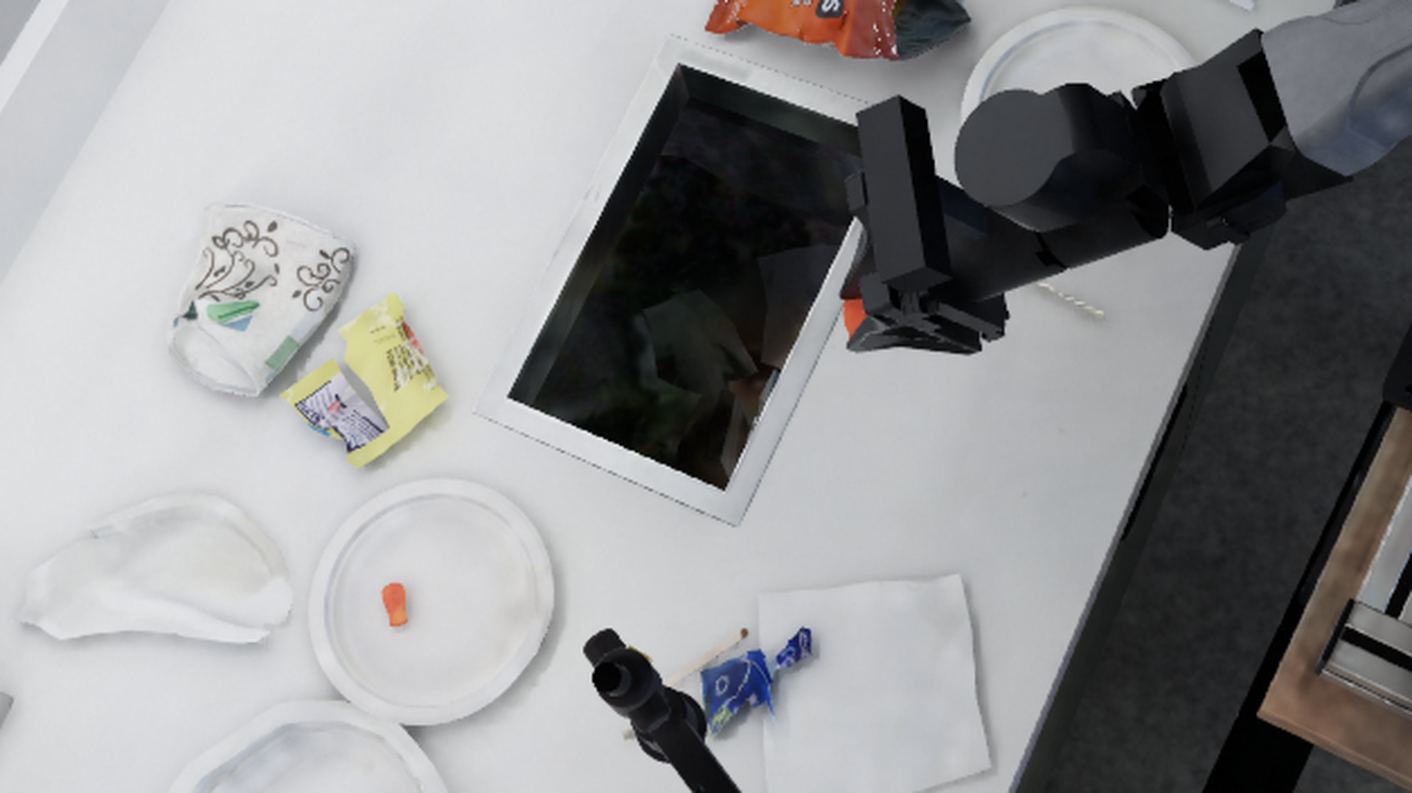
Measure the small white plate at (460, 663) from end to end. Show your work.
Real size ≈ 15.2 cm
Edges: (339, 691), (519, 510)
Size in the image = √((519 − 339)² + (691 − 510)²) = 255 px
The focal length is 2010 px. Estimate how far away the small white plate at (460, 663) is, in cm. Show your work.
Distance from the camera = focal length × real size / size in the image = 2010 × 15.2 / 255 = 119.8 cm
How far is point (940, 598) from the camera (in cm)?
116.5
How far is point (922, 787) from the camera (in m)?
1.128
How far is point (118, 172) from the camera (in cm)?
138.6
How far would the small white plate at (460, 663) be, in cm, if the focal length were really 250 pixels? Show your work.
Distance from the camera = focal length × real size / size in the image = 250 × 15.2 / 255 = 14.9 cm
